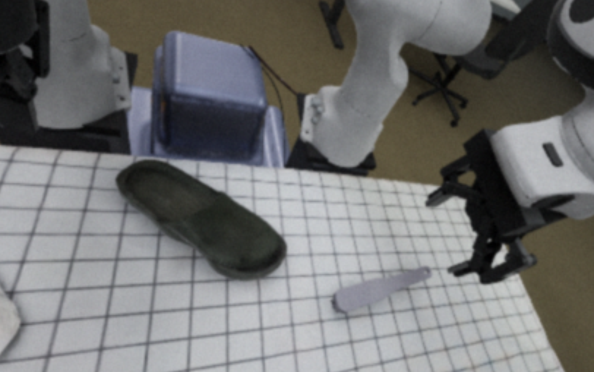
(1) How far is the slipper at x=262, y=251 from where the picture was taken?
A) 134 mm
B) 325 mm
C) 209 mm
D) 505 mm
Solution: D
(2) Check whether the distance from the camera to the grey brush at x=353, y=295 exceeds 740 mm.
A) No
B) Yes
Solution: A
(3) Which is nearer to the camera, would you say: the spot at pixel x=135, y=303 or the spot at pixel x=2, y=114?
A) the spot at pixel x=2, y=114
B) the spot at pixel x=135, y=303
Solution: A
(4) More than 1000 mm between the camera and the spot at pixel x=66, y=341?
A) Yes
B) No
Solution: B
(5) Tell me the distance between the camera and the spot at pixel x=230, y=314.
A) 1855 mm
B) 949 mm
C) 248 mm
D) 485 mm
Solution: D
